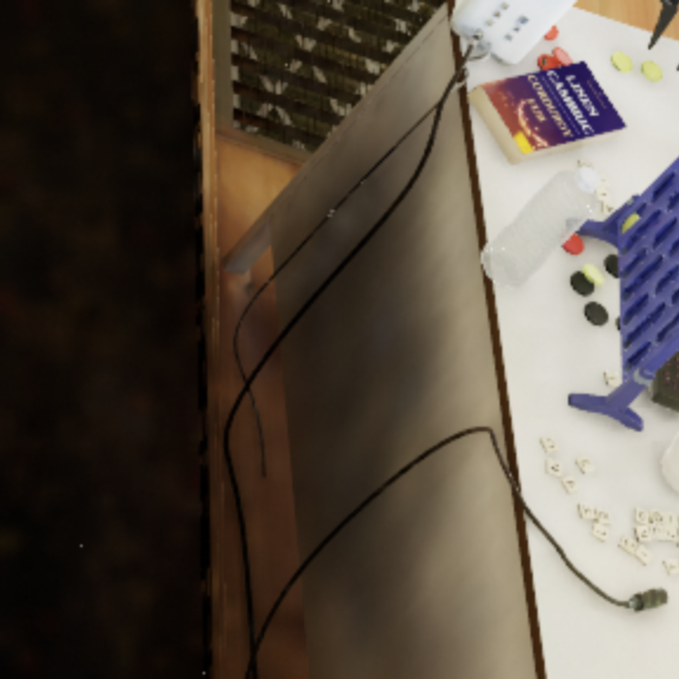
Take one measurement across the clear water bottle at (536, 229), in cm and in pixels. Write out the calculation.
True span: about 6.2 cm
Edge pixels: (518, 211), (557, 249)
Apparent span = sqrt((557 - 518)^2 + (249 - 211)^2) = 54 px
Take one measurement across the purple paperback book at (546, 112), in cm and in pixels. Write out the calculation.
True span: about 11.0 cm
Edge pixels: (536, 70), (557, 153)
Apparent span = sqrt((557 - 536)^2 + (153 - 70)^2) = 86 px
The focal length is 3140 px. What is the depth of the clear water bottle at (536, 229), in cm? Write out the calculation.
Distance from the camera = focal length * true span / apparent span = 3140 * 6.2 / 54 = 360.5 cm
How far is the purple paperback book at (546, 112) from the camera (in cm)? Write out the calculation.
Distance from the camera = focal length * true span / apparent span = 3140 * 11.0 / 86 = 401.6 cm
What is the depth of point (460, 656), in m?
3.53
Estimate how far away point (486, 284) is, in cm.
365.7
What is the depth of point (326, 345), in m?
3.98
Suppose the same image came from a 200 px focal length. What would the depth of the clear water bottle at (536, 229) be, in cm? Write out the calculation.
Distance from the camera = focal length * true span / apparent span = 200 * 6.2 / 54 = 23.0 cm
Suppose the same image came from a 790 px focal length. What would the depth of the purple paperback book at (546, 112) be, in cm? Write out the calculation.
Distance from the camera = focal length * true span / apparent span = 790 * 11.0 / 86 = 101.0 cm
